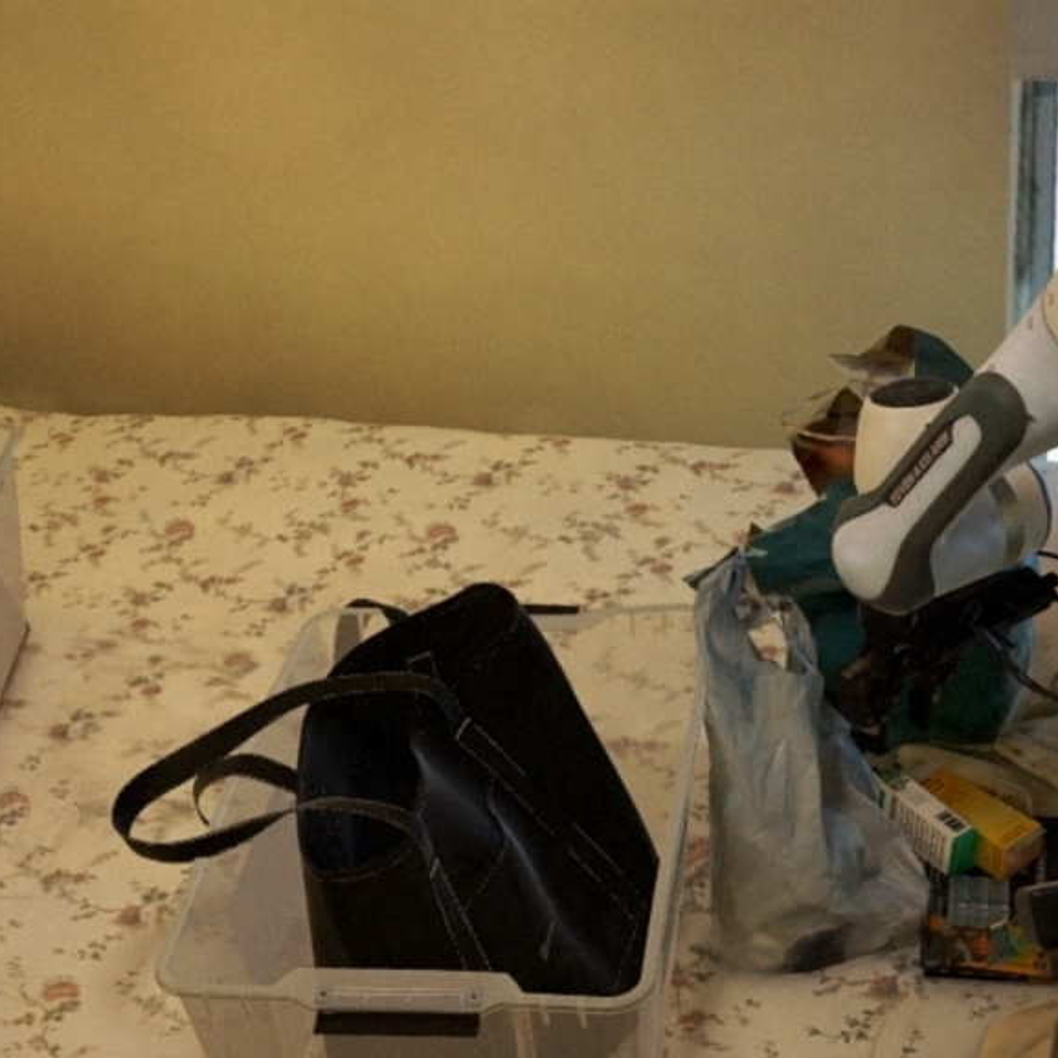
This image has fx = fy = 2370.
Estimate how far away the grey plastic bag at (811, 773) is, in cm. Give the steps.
Actual span: about 32.6 cm
Edges: (803, 615), (823, 969)
Apparent span = sqrt((823 - 803)^2 + (969 - 615)^2) = 355 px
Depth = focal length * actual span / apparent span = 2370 * 32.6 / 355 = 217.6 cm
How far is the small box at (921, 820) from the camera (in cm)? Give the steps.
Actual span: about 10.8 cm
Edges: (879, 785), (975, 864)
Apparent span = sqrt((975 - 879)^2 + (864 - 785)^2) = 124 px
Depth = focal length * actual span / apparent span = 2370 * 10.8 / 124 = 206.4 cm
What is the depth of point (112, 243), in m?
3.419
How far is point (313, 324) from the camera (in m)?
3.347
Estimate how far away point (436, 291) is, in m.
3.231
